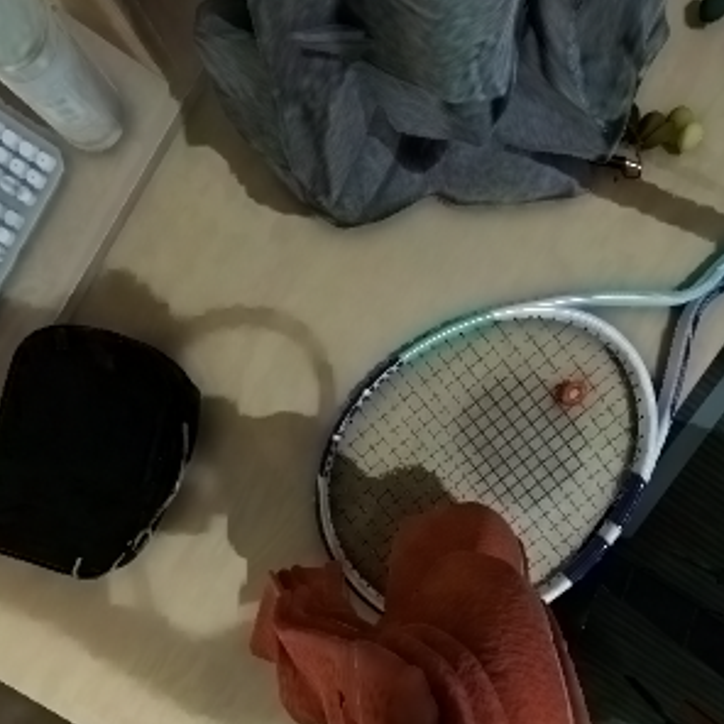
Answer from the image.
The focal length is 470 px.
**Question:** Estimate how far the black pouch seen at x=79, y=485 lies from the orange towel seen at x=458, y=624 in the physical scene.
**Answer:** 392 millimetres

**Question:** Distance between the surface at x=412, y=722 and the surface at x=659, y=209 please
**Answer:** 513 millimetres

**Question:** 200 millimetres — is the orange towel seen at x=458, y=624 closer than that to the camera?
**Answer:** Yes

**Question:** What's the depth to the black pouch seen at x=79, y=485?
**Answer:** 408 millimetres

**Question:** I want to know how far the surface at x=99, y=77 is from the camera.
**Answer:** 461 millimetres

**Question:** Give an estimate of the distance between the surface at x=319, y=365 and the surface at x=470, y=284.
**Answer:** 166 millimetres

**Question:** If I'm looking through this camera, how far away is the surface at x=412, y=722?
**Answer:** 90 millimetres

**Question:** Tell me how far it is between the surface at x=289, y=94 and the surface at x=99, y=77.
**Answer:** 238 millimetres

